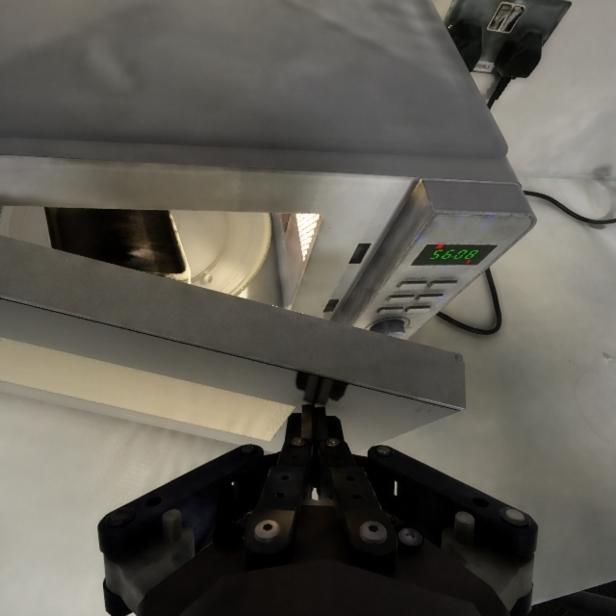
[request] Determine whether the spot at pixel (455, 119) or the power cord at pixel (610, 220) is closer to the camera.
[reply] The spot at pixel (455, 119).
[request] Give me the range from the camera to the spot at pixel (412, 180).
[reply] 228 millimeters.
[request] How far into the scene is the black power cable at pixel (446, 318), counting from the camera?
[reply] 487 millimeters.
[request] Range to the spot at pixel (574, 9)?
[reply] 430 millimeters.
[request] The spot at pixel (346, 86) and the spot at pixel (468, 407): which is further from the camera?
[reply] The spot at pixel (468, 407).
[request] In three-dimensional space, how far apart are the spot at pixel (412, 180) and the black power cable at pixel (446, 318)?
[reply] 297 millimeters.
